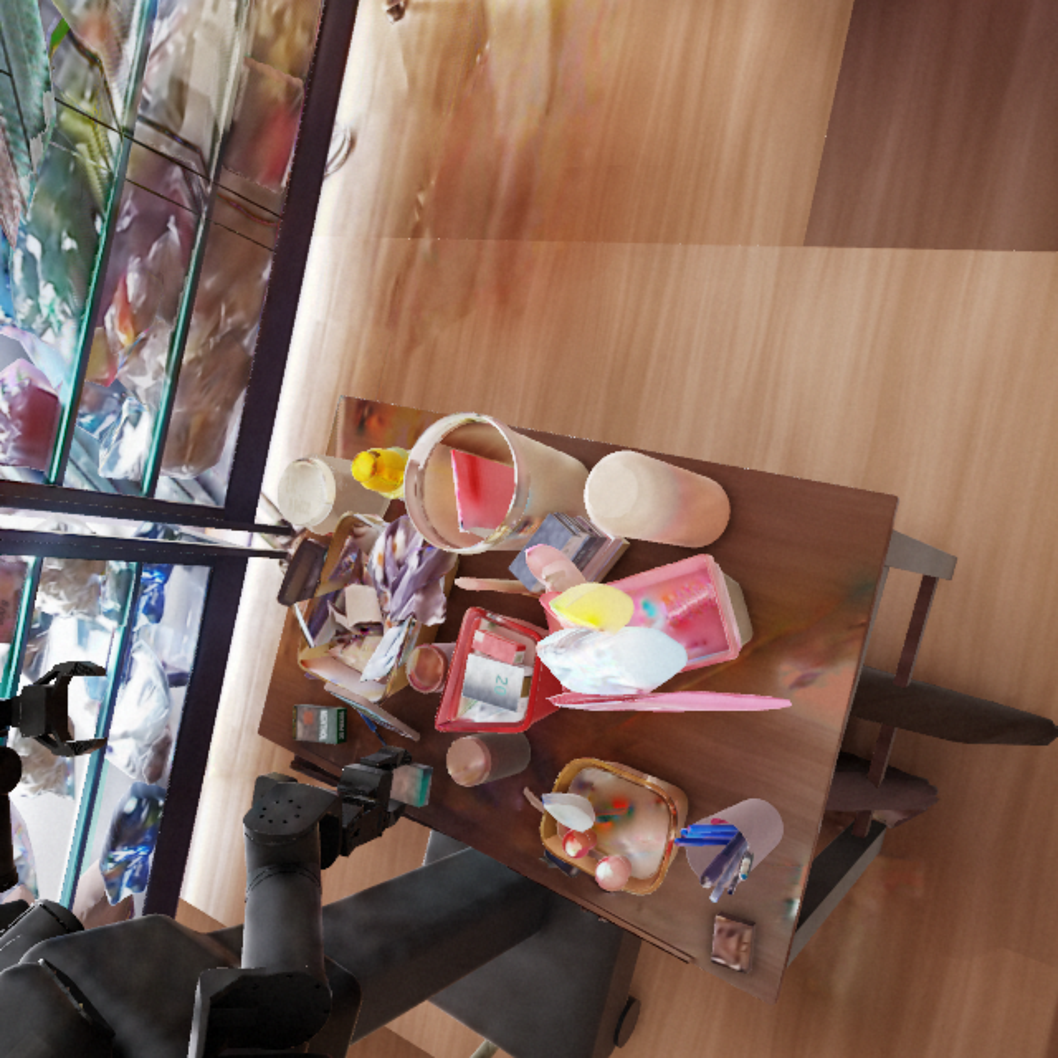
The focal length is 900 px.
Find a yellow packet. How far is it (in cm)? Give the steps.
Pixel: (612, 607)
Edge pixels: (553, 600), (631, 615)
Size in pixels = √((631 - 553)² + (615 - 600)²) = 79 px
True size ≈ 8.0 cm
Depth = focal length × true size / size in pixels = 900 × 8.0 / 79 = 91.1 cm
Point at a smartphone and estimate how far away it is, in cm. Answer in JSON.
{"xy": [374, 711], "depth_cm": 124.1}
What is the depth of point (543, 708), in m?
1.171
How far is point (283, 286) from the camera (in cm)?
236.3
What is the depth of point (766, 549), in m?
1.104
